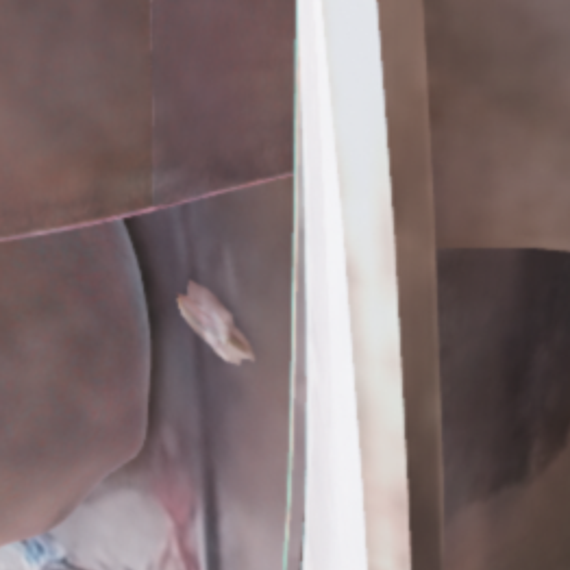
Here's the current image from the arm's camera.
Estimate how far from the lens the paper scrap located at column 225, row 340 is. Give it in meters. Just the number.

0.577

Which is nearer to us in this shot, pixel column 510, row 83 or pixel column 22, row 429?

pixel column 510, row 83

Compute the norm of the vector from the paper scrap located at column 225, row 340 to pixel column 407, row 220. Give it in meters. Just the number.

0.520

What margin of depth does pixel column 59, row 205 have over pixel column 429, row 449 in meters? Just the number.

0.287

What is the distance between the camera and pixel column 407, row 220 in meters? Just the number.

0.059

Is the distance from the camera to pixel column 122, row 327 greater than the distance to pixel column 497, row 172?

yes

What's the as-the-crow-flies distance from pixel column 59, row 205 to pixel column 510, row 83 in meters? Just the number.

0.202

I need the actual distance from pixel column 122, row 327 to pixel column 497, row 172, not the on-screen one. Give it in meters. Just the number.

0.429

